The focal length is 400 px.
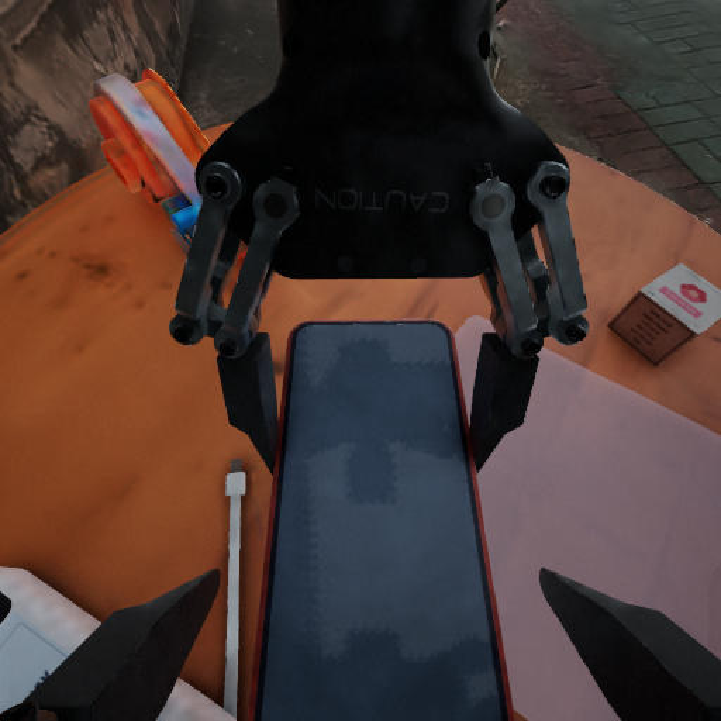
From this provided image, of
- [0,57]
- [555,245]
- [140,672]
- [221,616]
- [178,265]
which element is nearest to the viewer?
[140,672]

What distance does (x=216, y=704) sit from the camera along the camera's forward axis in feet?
0.592

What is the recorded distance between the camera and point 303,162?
0.096 meters

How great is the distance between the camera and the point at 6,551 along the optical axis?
0.218m

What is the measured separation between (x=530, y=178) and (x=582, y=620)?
0.110 metres

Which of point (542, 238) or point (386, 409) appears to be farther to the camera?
point (386, 409)

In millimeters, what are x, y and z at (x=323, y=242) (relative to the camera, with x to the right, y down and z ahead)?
(-10, -31, 105)

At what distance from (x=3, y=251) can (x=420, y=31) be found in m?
0.405

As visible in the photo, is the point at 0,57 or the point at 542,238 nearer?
the point at 542,238

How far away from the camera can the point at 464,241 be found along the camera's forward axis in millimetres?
106

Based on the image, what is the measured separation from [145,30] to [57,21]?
1.954 ft

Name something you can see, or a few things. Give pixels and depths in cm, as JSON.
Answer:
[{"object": "red cased phone", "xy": [376, 490], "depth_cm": 14.7}, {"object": "small white box", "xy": [669, 321], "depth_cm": 25.5}, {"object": "orange tape dispenser", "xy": [127, 116], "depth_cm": 27.9}]

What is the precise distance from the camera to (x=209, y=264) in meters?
0.102

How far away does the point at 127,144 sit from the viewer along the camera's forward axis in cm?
28.8

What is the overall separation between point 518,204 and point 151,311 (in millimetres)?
282

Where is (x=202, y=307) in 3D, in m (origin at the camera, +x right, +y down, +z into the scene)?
(-0.045, -0.015, 0.113)

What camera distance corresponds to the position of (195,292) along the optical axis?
0.105 m

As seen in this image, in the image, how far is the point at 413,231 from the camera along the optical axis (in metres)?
0.104
